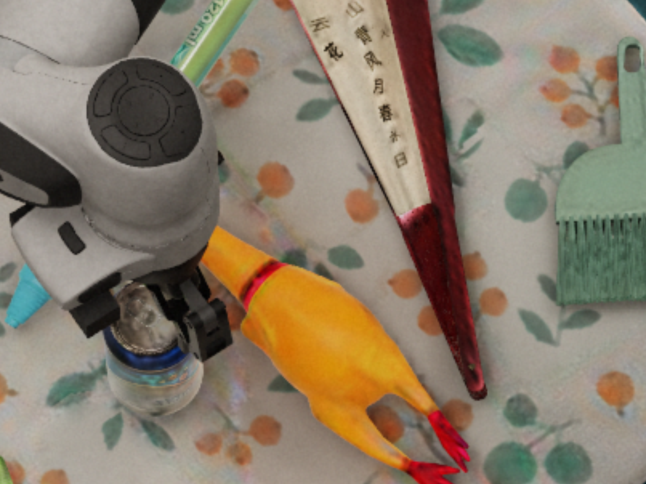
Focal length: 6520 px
(1) What's the camera's distance to the yellow rubber chicken near <340, 391>? Use a full sentence.
Solution: The yellow rubber chicken near <340, 391> sits 4.4 m from the camera.
(2) Quick check: how far is the spot at pixel <10, 137> from the light green small brush near <625, 178>? Use a full sentence.
Solution: The distance from the spot at pixel <10, 137> to the light green small brush near <625, 178> is 0.6 m.
(3) What is the distance between the camera and the light green small brush near <625, 178>? Use a full sentence.
Solution: The light green small brush near <625, 178> lies at roughly 4.5 m from the camera.
